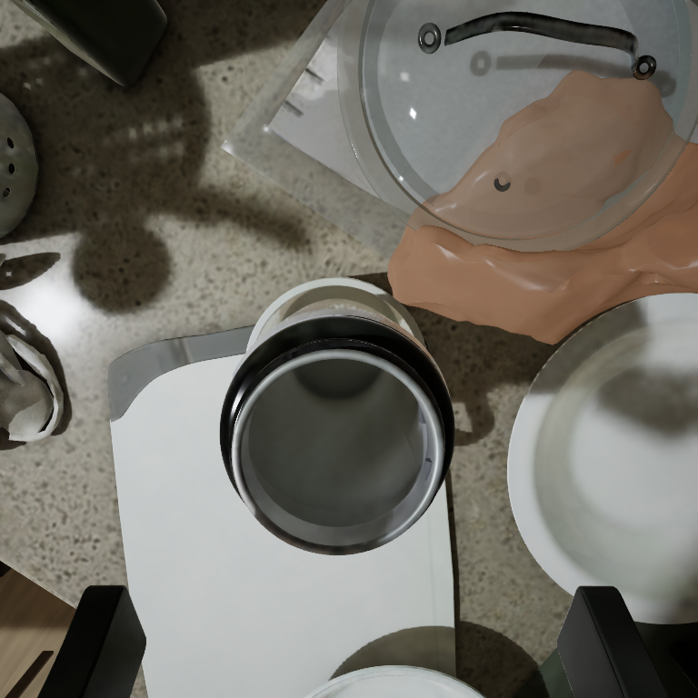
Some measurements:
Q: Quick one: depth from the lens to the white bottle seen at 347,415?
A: 291 millimetres
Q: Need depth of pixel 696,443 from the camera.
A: 370 millimetres
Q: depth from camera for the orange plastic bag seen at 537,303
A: 271 millimetres
